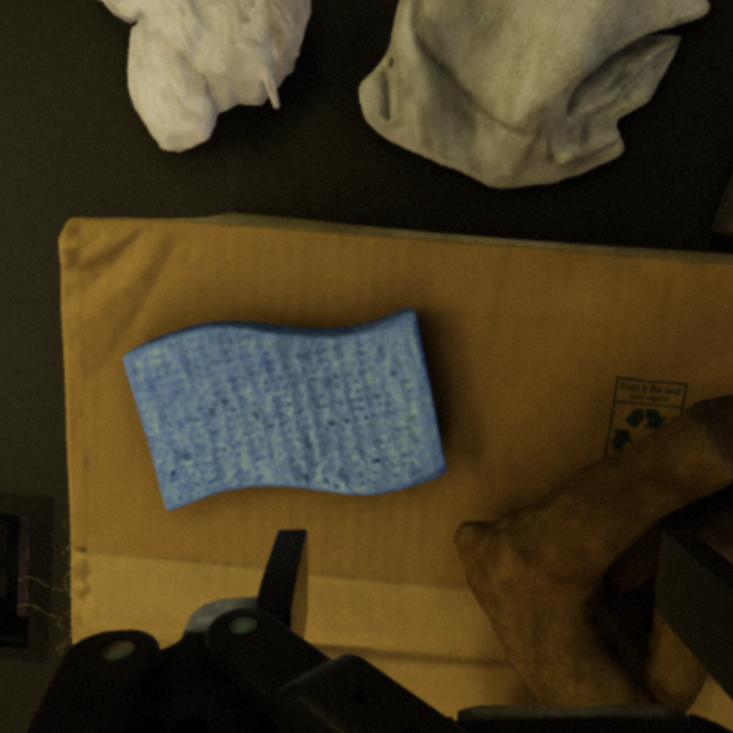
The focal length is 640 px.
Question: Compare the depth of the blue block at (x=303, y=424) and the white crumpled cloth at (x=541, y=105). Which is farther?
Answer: the white crumpled cloth

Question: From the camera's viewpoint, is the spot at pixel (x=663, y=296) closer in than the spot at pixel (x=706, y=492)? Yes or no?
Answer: no

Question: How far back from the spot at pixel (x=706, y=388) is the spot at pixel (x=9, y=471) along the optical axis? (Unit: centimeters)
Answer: 29.7 centimetres

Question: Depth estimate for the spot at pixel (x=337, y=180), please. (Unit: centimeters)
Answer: 49.0 centimetres

